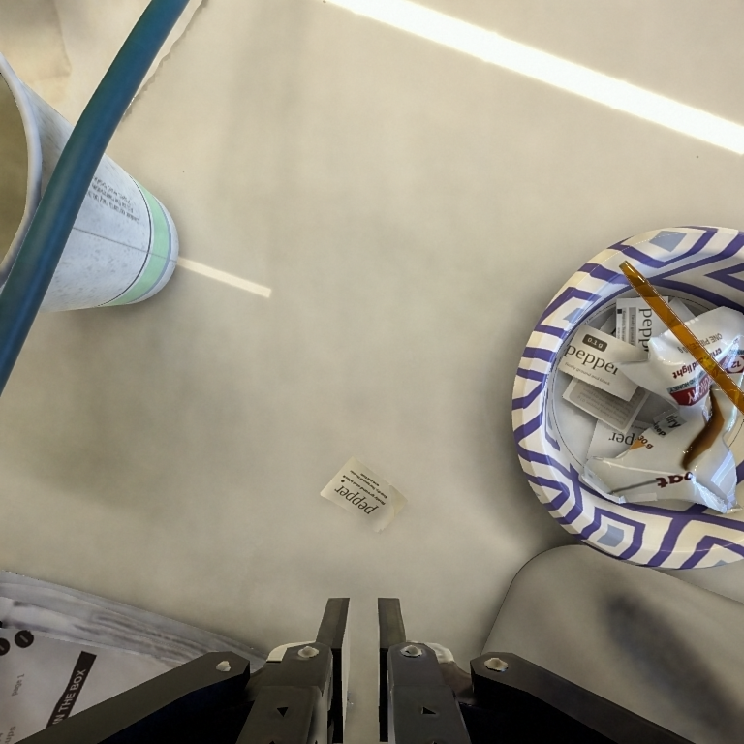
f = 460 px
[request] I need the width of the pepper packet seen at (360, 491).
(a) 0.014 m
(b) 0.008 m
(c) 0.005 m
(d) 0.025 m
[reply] (d)
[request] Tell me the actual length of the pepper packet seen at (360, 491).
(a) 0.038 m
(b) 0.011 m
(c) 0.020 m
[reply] (a)
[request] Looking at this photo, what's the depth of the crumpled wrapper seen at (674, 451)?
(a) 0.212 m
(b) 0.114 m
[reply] (a)
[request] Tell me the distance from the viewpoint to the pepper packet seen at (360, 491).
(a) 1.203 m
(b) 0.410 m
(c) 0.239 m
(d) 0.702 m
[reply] (c)
